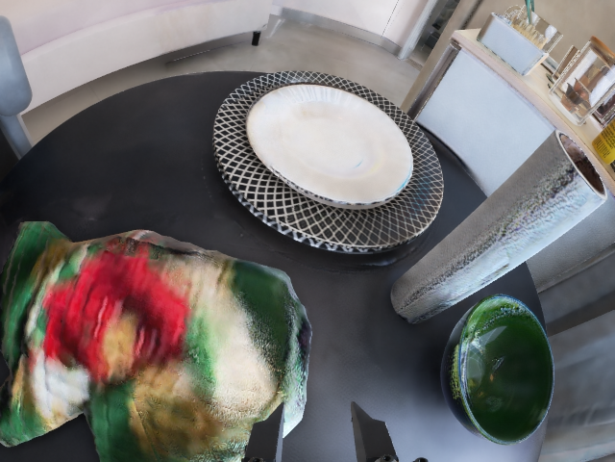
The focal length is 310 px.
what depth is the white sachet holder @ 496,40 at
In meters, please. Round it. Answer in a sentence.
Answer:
The white sachet holder @ 496,40 sits about 0.30 meters away.
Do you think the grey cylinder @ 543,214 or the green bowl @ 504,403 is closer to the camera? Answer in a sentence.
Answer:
The grey cylinder is nearer the lens.
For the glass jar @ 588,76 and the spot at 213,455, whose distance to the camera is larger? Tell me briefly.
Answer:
Farther: the glass jar @ 588,76
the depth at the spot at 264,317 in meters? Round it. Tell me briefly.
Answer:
Close to 0.24 meters.
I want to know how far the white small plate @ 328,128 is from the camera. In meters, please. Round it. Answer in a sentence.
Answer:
Its depth is about 0.35 meters.
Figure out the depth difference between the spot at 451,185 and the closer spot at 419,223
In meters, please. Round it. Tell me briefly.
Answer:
Approximately 0.10 meters.
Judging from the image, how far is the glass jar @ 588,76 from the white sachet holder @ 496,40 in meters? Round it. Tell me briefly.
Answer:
Around 0.13 meters.
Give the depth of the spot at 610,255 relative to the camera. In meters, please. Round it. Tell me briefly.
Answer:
Close to 0.30 meters.
